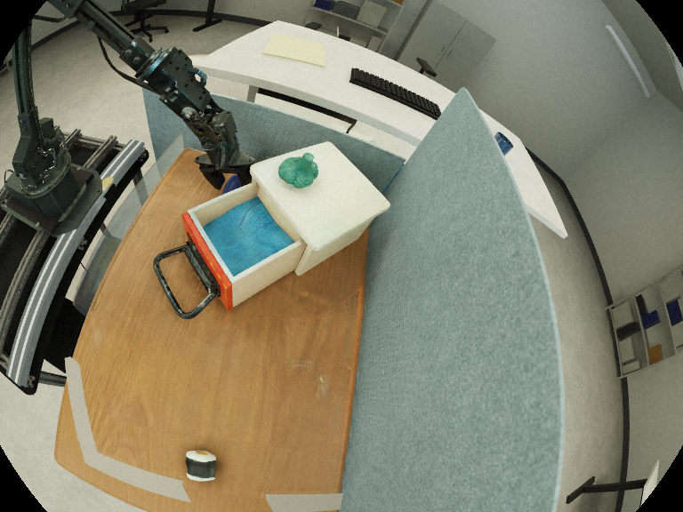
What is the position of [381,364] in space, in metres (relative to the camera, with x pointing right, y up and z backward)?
(0.049, -0.135, -0.315)

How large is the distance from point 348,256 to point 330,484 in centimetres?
35.8

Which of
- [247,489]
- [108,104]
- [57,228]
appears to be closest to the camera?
[247,489]

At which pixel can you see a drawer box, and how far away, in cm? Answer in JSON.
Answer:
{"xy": [354, 197], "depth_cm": 37.7}

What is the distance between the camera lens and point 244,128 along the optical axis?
0.420m

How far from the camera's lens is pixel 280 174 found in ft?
1.076

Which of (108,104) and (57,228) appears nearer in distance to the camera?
(57,228)

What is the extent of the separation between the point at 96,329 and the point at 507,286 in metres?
0.468

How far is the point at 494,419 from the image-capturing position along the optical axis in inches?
5.35

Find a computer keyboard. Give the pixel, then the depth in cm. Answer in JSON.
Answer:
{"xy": [365, 83], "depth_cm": 73.2}

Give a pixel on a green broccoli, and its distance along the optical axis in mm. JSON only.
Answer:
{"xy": [293, 168], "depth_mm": 326}

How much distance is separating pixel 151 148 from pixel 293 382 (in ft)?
5.039

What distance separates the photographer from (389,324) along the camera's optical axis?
1.080ft

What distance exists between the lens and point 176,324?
0.303 meters

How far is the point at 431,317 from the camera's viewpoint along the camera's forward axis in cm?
25.0

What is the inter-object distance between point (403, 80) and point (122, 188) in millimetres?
1056

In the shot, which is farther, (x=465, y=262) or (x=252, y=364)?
(x=252, y=364)

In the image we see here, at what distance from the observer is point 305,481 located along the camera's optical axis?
0.261 meters

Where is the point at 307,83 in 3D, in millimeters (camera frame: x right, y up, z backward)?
(-95, 482, -639)

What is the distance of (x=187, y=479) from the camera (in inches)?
8.27
